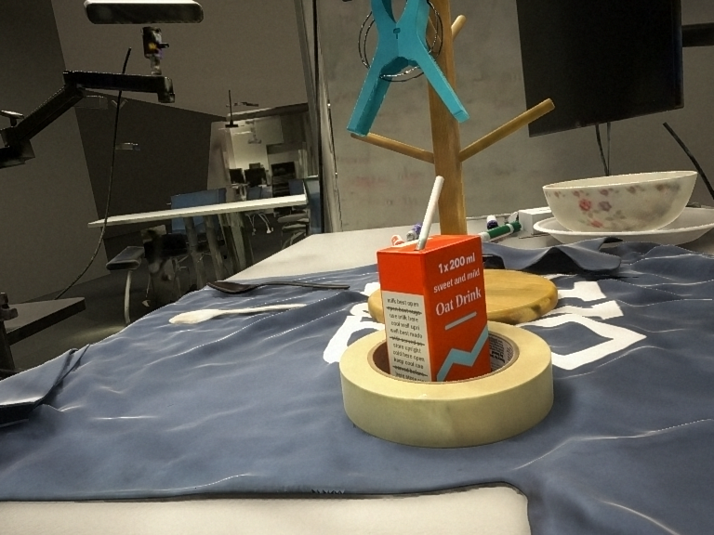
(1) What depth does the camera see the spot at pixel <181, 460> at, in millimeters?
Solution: 233 millimeters.
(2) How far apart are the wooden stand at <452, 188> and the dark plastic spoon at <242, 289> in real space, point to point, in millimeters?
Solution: 303 millimeters.
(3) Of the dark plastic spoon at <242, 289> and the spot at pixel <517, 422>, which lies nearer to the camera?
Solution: The spot at pixel <517, 422>.
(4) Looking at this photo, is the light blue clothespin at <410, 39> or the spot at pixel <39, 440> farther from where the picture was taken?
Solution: The light blue clothespin at <410, 39>.
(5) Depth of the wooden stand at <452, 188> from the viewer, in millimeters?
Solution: 413 millimeters.
